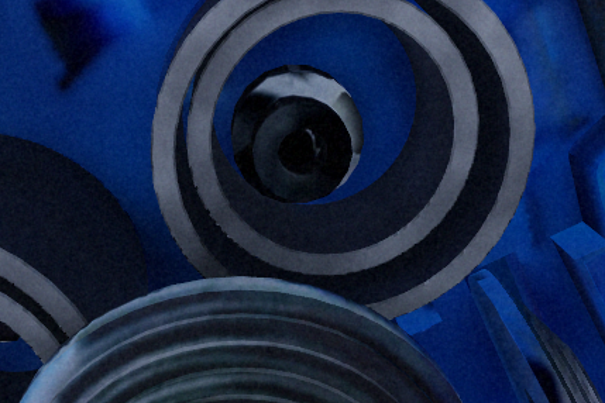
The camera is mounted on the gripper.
A gripper closing on the small round metal fitting @ column 279, row 113 needs an opening of about 3.4 centimetres.
